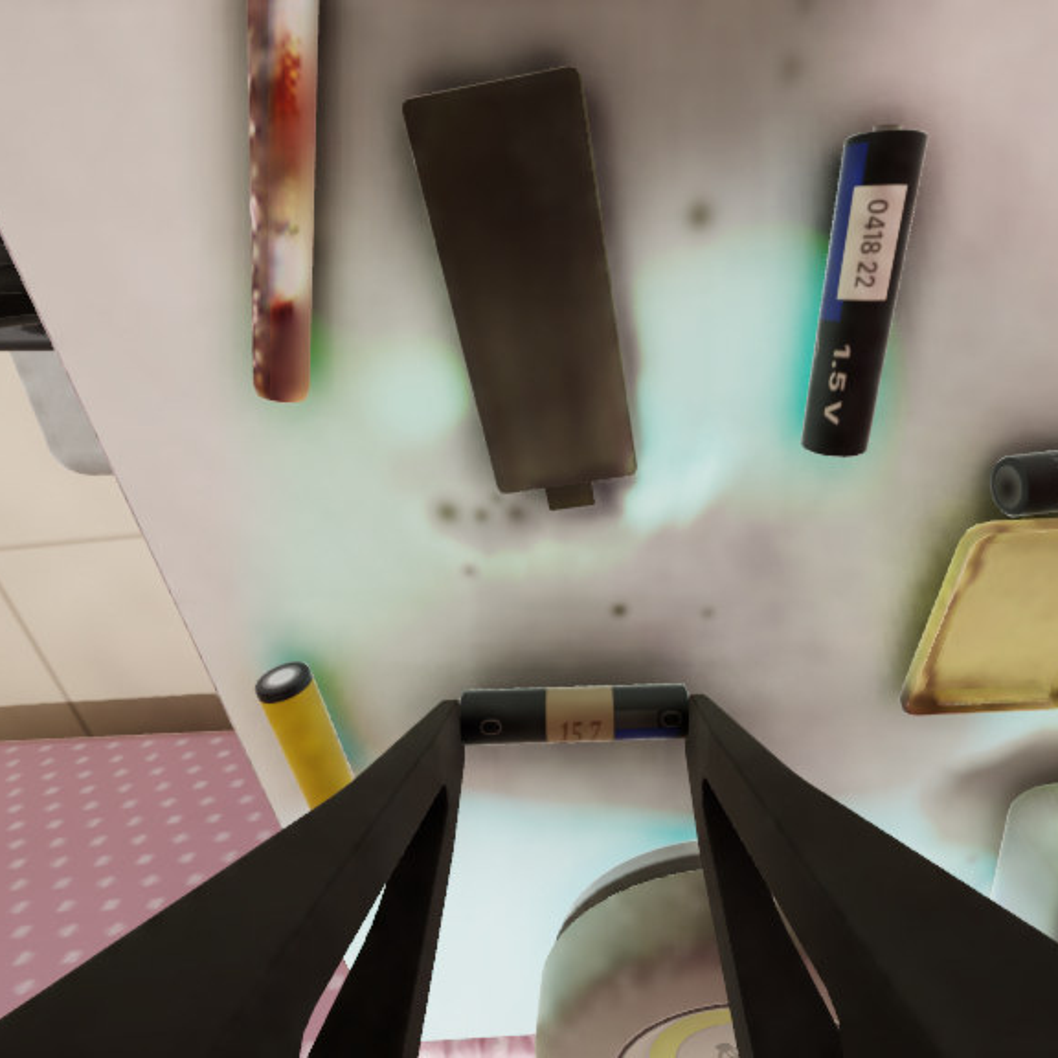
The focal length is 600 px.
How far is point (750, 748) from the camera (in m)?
0.086
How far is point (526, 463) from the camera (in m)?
0.101
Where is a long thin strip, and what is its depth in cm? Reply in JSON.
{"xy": [289, 184], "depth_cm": 8.0}
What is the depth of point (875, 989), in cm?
4.7
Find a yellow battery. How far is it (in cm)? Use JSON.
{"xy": [327, 770], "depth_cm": 12.3}
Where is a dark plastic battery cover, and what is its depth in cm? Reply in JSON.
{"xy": [531, 395], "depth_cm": 9.6}
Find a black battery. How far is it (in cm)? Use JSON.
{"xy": [478, 722], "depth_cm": 11.0}
